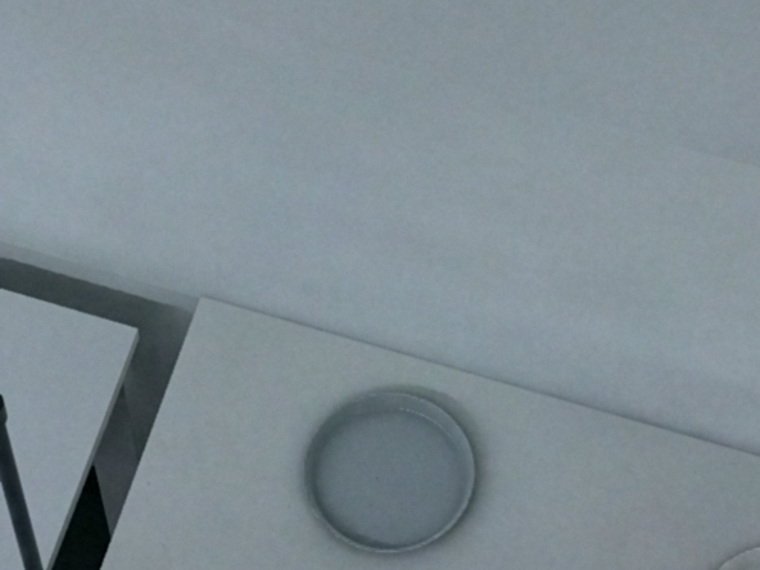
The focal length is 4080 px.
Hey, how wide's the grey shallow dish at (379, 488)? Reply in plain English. The width of the grey shallow dish at (379, 488) is about 19 cm.
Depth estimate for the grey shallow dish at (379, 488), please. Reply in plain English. In this image, the depth of the grey shallow dish at (379, 488) is roughly 441 cm.
